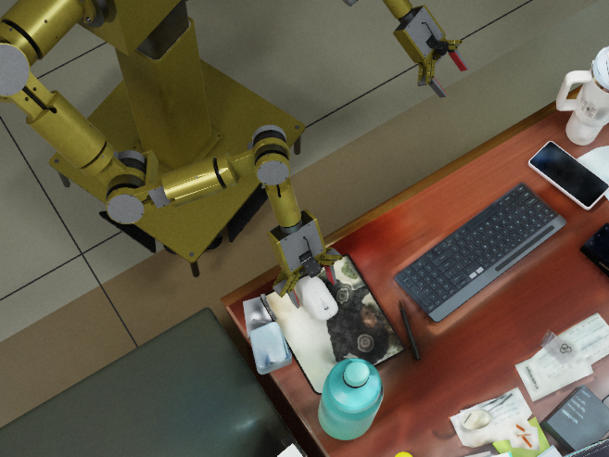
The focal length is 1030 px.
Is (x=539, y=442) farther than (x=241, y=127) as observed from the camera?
No

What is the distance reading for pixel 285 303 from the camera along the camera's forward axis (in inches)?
83.13

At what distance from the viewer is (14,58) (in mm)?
1808

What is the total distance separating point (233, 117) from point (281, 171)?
98.3 centimetres

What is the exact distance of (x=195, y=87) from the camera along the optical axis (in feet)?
8.15

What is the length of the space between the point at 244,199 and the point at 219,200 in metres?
0.07

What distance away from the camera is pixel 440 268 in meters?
2.13

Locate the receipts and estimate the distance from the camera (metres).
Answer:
[591,333], 2.092 metres

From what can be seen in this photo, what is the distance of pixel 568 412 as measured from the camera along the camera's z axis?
1.98 metres

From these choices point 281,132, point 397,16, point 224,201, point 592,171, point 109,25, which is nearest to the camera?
point 281,132

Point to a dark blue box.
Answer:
(579, 419)

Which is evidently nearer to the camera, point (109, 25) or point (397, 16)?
point (109, 25)

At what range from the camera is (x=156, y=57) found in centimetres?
225.5

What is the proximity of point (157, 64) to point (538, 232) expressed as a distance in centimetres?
89.4

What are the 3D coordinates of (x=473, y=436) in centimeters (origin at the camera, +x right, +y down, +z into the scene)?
(32.8, 40.4, 199.9)

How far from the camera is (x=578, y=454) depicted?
5.259 ft

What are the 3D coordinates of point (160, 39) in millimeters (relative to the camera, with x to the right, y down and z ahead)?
(-309, -406, 2216)

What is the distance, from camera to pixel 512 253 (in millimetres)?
2145

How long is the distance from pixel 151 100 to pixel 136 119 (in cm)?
17.6
